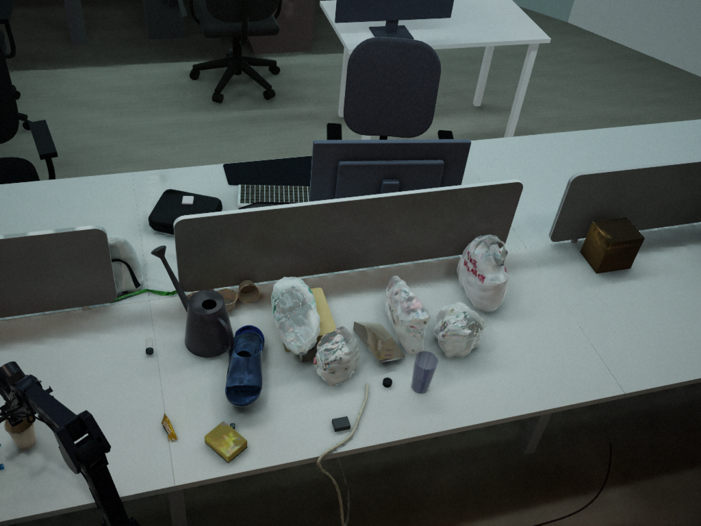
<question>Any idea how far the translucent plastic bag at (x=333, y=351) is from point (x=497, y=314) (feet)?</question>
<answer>2.2</answer>
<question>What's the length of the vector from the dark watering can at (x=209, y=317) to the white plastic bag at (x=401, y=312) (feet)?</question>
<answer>2.0</answer>
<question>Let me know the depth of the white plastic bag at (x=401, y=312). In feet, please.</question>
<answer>7.7</answer>
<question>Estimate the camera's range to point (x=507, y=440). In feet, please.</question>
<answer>10.1</answer>
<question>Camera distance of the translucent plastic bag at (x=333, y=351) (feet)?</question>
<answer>7.3</answer>
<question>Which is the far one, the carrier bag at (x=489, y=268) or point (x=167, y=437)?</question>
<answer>carrier bag at (x=489, y=268)</answer>
